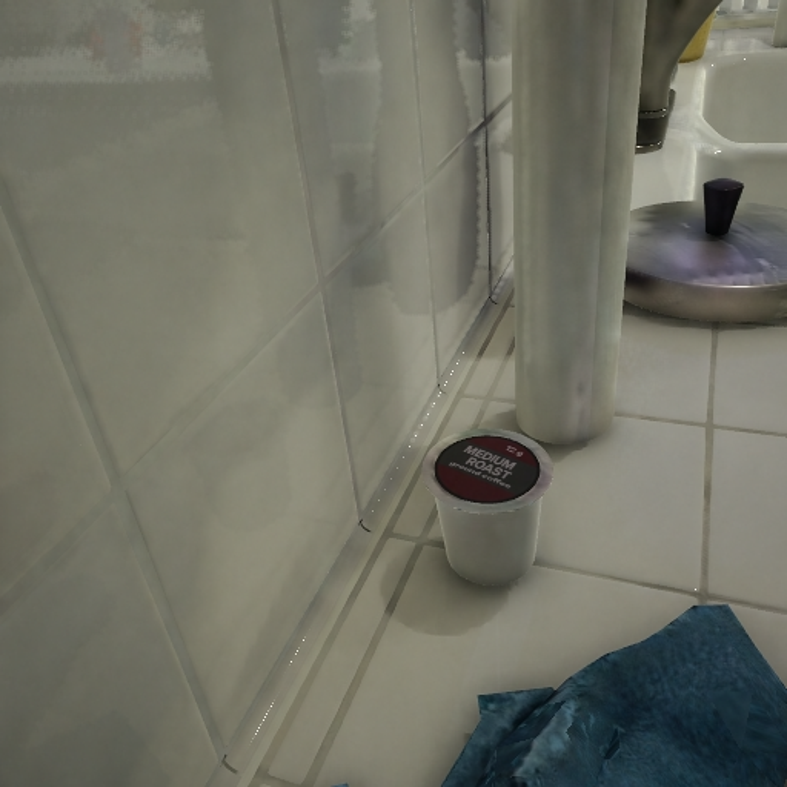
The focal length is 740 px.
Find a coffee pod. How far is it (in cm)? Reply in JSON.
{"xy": [497, 517], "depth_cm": 26.4}
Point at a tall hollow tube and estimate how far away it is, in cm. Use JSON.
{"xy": [567, 349], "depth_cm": 32.8}
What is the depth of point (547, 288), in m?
0.315
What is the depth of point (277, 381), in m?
0.236
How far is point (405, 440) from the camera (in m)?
0.362
